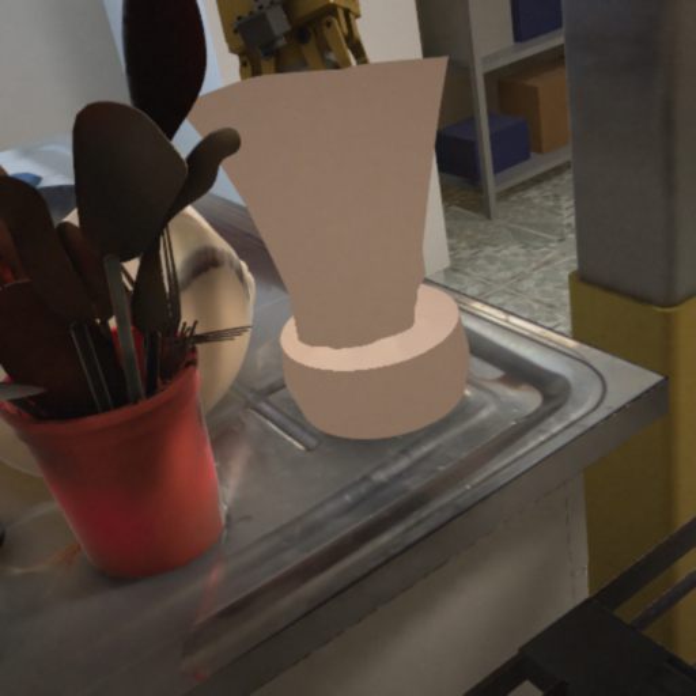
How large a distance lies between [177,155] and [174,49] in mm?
98

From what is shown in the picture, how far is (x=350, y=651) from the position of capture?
561mm

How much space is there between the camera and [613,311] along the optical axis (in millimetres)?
1080

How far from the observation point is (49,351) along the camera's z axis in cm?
47.3

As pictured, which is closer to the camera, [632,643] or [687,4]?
[632,643]

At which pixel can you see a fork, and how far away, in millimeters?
[174,364], 500 millimeters

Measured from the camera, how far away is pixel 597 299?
1.094m

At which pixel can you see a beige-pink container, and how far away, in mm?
(363,132), 528 mm

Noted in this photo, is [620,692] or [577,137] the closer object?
[620,692]

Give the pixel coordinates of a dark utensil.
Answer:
[63, 286]

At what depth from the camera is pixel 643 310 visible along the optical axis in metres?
1.039

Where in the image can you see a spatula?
(112, 174)

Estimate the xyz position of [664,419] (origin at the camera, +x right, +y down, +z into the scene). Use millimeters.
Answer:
(373, 84, 1088)

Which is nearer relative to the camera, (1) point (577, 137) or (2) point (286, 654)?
(2) point (286, 654)

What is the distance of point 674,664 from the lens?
1.794ft

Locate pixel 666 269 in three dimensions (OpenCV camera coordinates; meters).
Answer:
(0.347, -0.085, 1.003)

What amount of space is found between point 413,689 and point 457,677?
0.040 m

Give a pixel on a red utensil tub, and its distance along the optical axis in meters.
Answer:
(159, 519), 0.522 meters

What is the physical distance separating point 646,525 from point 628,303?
32.1 centimetres

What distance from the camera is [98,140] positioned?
388 millimetres

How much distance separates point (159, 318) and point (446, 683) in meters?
0.333

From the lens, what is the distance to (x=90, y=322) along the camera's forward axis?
43.9cm
